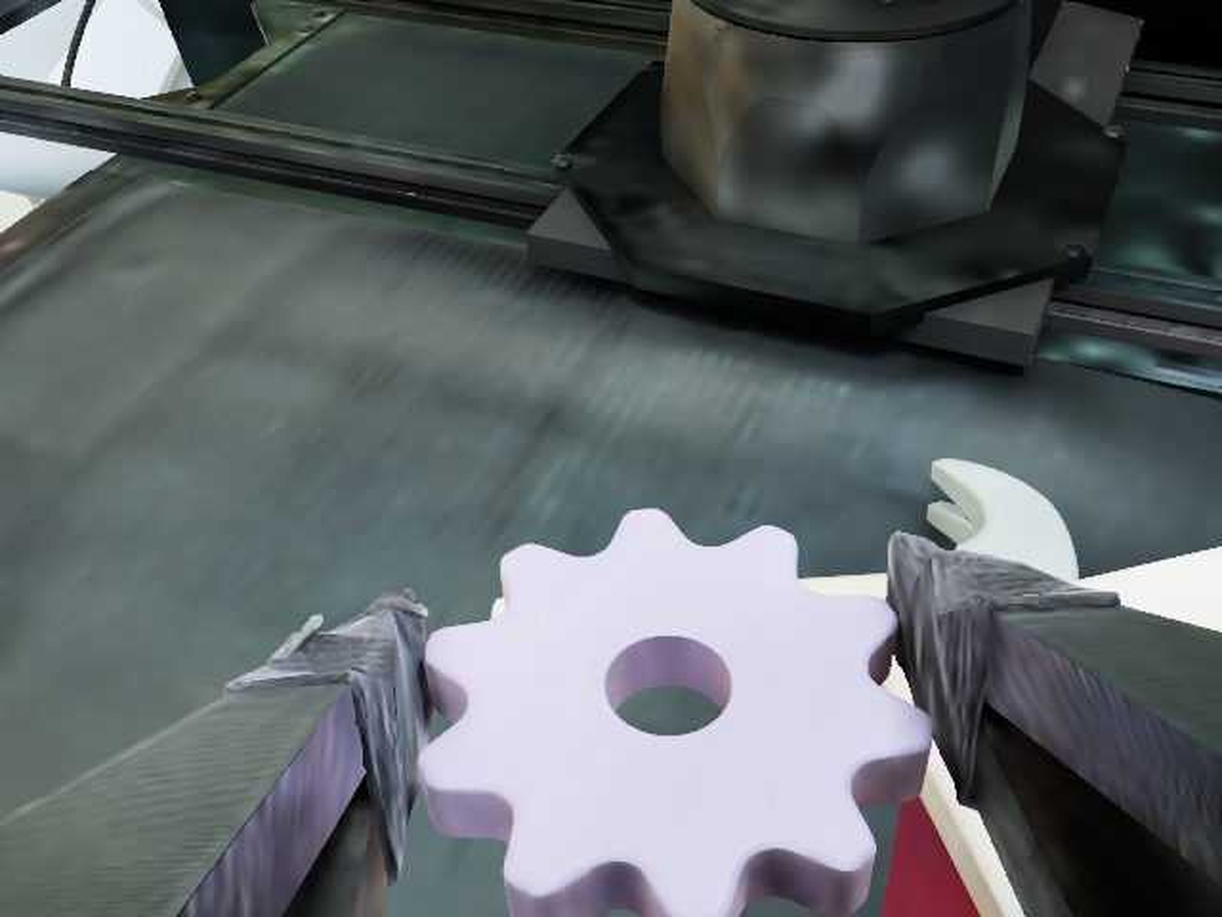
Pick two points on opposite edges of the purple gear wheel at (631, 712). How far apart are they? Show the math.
Real span ≈ 5.2 cm
Edges: (437, 712), (923, 712)
Span in pixels = 923 − 437 = 486 px
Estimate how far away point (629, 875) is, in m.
0.120
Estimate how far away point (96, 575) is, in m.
0.386
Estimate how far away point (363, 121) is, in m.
0.605
